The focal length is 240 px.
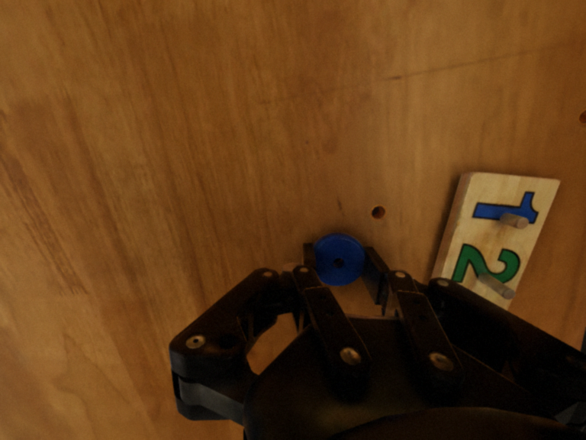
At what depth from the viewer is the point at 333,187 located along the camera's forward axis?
0.157 m

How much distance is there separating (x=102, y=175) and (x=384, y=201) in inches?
7.35

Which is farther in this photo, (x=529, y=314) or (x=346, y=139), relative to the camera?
(x=529, y=314)

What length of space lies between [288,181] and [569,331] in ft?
0.812

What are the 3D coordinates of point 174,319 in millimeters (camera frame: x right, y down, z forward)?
(-94, 79, 189)

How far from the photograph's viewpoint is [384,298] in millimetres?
129

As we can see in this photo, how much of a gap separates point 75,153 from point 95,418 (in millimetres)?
242

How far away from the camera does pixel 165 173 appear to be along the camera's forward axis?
15.6 cm

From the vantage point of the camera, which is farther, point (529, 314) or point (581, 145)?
point (529, 314)

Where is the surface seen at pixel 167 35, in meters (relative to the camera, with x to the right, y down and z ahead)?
(-0.070, -0.103, 0.134)

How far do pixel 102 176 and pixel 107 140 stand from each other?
0.076 ft

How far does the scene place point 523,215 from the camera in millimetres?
148

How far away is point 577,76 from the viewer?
13.7 centimetres

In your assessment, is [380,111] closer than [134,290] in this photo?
Yes

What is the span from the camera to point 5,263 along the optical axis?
6.98 inches

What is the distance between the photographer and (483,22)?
130mm

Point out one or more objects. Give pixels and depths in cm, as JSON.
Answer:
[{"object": "blue disk", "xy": [347, 246], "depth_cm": 15.6}, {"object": "wooden peg rack", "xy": [487, 207], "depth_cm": 14.7}]

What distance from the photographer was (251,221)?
0.165m
